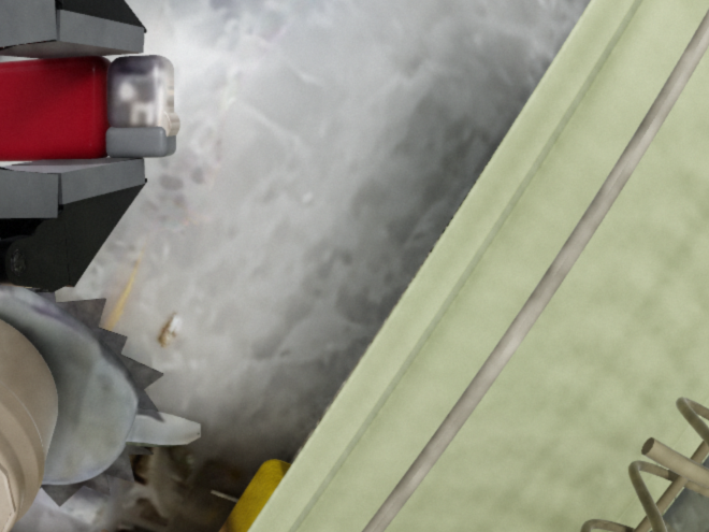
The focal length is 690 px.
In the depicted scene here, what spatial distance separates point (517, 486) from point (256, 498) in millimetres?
142

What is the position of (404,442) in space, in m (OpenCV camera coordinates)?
(0.016, 0.060, 0.228)

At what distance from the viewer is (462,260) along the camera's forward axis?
0.627 feet

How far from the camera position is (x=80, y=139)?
15.1cm

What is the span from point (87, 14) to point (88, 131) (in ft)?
0.107

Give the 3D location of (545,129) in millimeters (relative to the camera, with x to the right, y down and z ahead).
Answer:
(53, -38, 182)

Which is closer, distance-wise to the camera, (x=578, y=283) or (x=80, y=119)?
(x=80, y=119)

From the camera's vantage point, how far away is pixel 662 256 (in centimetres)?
24.0

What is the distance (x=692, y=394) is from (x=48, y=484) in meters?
0.332

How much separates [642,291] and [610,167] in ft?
0.195

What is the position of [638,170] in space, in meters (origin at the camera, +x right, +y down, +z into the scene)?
(0.096, -0.032, 0.216)

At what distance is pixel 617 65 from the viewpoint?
0.194 metres

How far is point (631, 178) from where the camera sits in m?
0.217

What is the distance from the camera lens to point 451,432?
5.46 inches

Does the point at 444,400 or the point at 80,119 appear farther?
the point at 444,400

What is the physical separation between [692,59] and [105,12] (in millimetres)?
122

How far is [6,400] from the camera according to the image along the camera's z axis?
0.255 m

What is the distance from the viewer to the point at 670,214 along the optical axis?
232 mm

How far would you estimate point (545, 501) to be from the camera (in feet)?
0.914
